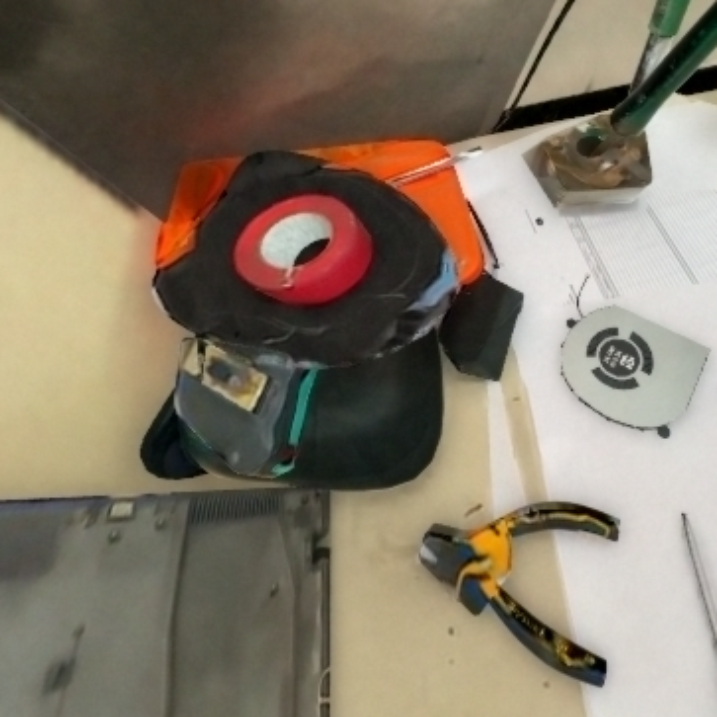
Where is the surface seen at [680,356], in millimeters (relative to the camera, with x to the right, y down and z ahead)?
(230, -8, 272)

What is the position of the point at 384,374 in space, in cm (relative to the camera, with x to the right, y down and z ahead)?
(2.6, -0.3, 29.4)

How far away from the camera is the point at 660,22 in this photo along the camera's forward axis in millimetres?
196

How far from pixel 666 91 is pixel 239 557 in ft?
1.204

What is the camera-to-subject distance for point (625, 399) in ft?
0.923

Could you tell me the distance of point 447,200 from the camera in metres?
0.266

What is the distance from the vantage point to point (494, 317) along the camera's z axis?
1.039ft

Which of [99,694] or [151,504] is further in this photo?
[151,504]

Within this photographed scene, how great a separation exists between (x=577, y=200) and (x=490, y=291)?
0.114m

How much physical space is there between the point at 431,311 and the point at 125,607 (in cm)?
18.0

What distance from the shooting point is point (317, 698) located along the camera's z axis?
0.314 m

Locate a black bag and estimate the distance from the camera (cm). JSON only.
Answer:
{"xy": [344, 449], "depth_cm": 29.8}

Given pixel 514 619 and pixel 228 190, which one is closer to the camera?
pixel 514 619

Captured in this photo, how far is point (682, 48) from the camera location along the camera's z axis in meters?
0.172

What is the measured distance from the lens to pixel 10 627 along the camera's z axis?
22.6 cm

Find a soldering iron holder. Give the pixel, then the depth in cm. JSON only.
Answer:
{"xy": [613, 168], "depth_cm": 29.1}

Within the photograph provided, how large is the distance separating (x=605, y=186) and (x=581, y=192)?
1.9 cm

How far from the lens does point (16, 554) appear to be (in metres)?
0.230

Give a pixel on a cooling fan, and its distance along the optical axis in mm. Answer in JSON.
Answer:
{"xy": [603, 364], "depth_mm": 292}
